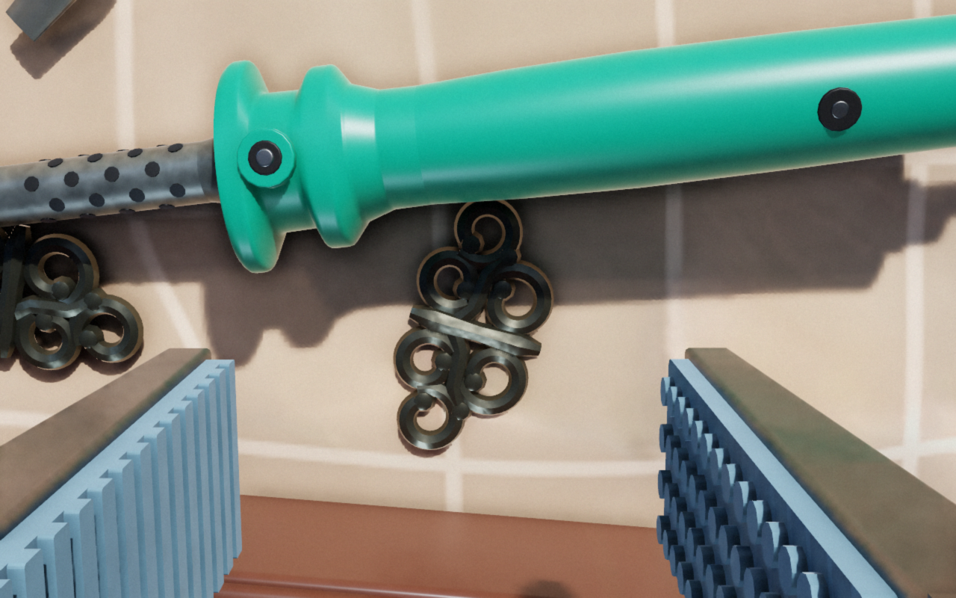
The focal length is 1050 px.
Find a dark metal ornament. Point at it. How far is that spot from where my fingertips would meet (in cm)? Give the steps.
Where the fingertips would meet: pixel (448, 453), depth ≈ 11.7 cm
Dark metal ornament: pixel (508, 347), depth ≈ 17.9 cm
Forward = object depth - fingertip depth = 17.9 - 11.7 = 6.2 cm
Right of the fingertips ≈ 0.8 cm
Down from the fingertips ≈ -0.9 cm
Total distance = sqrt(forward^2 + right^2 + down^2) = sqrt(6.2^2 + 0.8^2 + (-0.9)^2) = 6.3 cm
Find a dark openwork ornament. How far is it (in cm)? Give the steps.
Position in the image: (54, 301)
Edge pixels: (71, 236), (71, 362)
Size in the image = 362 - 236 = 126 px
Actual size ≈ 2.2 cm
Distance from the camera = focal length * actual size / size in the image = 1050 * 2.2 / 126 = 18.3 cm
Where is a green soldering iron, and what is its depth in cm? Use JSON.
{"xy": [361, 138], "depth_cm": 15.4}
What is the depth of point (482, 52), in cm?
17.4
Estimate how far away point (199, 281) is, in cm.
18.2
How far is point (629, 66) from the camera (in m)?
0.152
